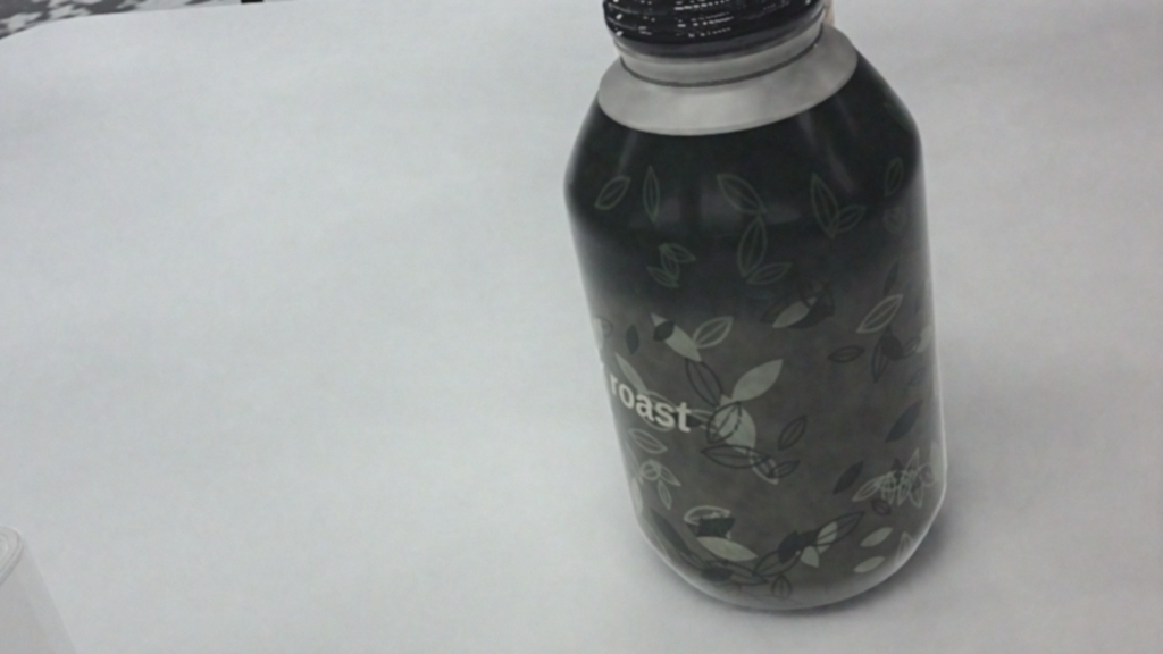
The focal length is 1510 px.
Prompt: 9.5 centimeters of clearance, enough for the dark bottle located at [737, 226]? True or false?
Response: True

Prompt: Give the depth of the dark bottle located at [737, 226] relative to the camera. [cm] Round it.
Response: 25

